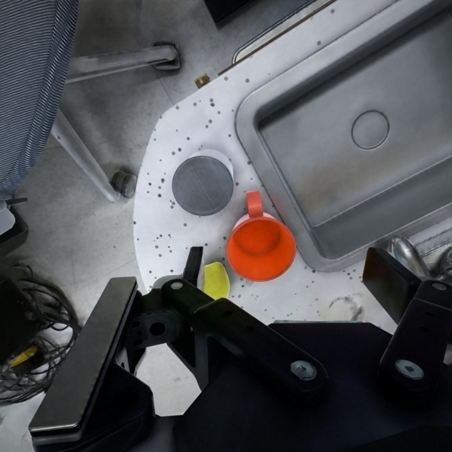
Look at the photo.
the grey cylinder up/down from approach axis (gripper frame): 2.3 centimetres up
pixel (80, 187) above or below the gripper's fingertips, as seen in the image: above
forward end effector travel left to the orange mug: 10.6 centimetres
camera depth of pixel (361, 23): 22.8 centimetres
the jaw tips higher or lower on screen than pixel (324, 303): higher
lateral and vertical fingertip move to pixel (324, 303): 7.1 centimetres right, 11.0 centimetres down
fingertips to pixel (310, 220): 19.1 centimetres
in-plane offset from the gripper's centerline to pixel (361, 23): 7.3 centimetres right, 14.1 centimetres up
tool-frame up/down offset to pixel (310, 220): 4.2 centimetres down
